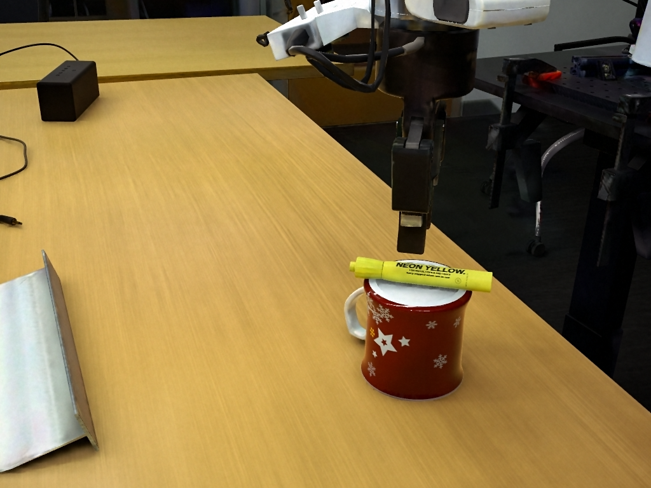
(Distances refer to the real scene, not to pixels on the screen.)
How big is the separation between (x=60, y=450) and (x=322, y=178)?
0.640 meters

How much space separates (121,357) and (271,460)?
0.203 m

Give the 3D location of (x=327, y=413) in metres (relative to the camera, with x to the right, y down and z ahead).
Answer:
(0.002, 0.142, 0.639)

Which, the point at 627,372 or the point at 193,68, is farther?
the point at 627,372

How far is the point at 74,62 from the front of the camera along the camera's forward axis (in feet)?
4.945

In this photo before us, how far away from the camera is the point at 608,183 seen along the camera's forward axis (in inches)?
35.03

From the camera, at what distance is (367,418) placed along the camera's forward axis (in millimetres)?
635

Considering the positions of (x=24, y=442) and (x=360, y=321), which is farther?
(x=360, y=321)

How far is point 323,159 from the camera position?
122.4 cm

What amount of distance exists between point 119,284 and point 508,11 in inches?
20.85

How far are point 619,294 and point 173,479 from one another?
75.0 centimetres

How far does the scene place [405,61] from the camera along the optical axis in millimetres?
540

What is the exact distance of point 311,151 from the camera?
49.51 inches

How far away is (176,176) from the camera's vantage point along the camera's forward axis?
1.143m

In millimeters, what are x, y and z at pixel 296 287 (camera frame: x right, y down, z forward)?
(-32, 48, 837)

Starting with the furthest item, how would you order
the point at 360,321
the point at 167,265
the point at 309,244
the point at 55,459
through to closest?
the point at 309,244
the point at 167,265
the point at 360,321
the point at 55,459

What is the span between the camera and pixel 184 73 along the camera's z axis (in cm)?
174.0
